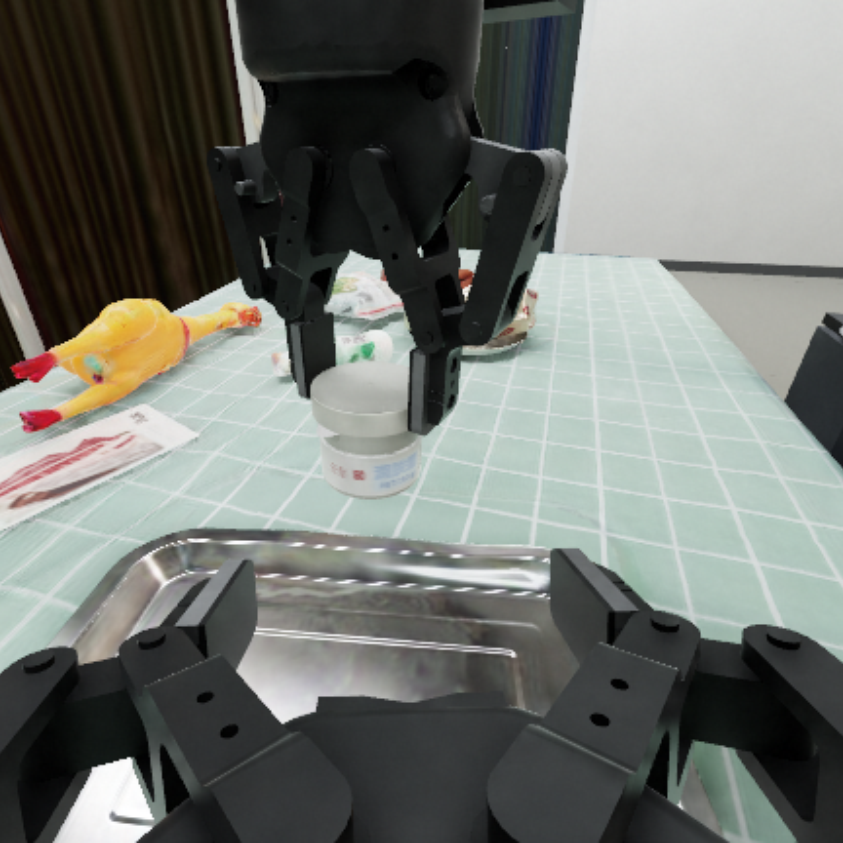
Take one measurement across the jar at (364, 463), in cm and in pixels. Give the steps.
Real size ≈ 4.6 cm
Endpoints: (322, 460), (421, 468)
Size in the image = √((421 − 322)² + (468 − 460)²) = 99 px
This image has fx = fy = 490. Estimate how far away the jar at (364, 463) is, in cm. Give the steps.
Distance = focal length × real size / size in the image = 490 × 4.6 / 99 = 22.8 cm
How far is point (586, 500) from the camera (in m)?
0.32
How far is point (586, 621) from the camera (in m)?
0.12
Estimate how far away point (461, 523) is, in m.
0.30
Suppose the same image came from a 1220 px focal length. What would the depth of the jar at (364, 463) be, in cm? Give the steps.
Distance = focal length × real size / size in the image = 1220 × 4.6 / 99 = 56.7 cm
